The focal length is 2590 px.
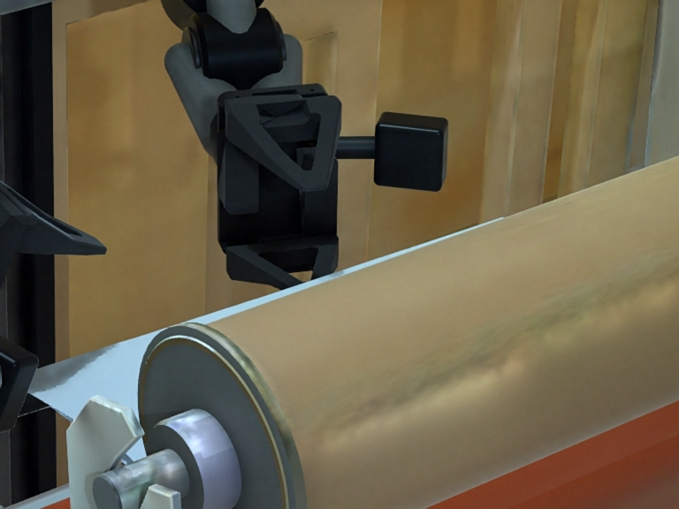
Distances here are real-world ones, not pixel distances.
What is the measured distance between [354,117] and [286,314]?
4.534 feet

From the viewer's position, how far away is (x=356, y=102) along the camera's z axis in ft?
7.36

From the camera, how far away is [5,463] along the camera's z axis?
177.3 centimetres

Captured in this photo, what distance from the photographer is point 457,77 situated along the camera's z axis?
3055 millimetres

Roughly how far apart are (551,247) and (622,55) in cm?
155.1

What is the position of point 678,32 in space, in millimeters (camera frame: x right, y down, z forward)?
(319, -209, 2438)

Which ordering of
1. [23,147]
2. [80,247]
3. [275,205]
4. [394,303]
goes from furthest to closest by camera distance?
[23,147]
[275,205]
[80,247]
[394,303]

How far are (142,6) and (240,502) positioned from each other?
188.3 cm

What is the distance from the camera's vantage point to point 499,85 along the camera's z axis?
239.0 cm

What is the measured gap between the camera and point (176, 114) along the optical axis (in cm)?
280.4

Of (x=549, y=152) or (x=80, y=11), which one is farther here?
(x=549, y=152)

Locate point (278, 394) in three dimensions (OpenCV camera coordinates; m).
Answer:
(-0.020, 0.046, 0.844)

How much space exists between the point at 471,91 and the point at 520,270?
2.18m

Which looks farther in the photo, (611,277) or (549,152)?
(549,152)

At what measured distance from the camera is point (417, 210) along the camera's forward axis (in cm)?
311.4

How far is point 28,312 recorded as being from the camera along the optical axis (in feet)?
5.70

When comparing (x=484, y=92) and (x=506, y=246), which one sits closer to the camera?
(x=506, y=246)

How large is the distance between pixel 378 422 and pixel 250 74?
751mm

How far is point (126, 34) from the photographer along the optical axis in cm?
271.2

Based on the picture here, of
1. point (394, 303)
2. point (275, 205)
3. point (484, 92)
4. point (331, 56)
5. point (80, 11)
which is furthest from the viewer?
point (484, 92)

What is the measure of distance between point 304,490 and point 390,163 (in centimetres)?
73.0

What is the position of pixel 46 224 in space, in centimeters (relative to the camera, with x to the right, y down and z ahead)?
(-14.9, -1.5, 132.0)

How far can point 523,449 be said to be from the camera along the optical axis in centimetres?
90.9
